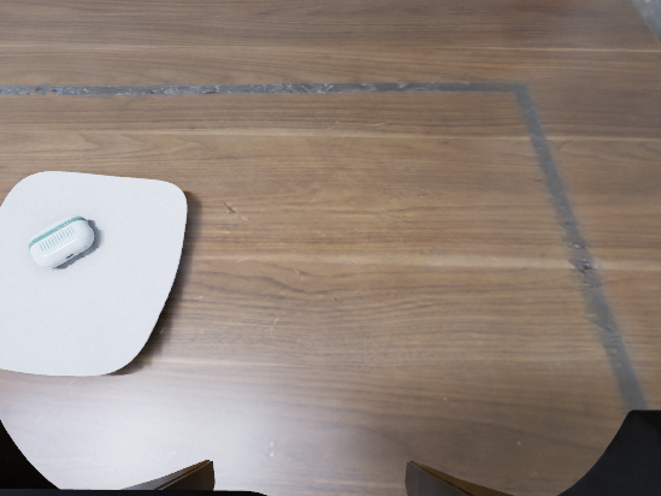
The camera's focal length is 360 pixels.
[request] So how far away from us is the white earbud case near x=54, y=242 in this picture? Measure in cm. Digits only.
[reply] 34.9
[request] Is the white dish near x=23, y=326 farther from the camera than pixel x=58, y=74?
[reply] no
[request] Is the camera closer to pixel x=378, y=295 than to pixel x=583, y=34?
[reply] yes
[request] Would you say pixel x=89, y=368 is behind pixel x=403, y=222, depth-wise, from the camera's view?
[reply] no
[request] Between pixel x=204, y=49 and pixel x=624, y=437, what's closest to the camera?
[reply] pixel x=624, y=437
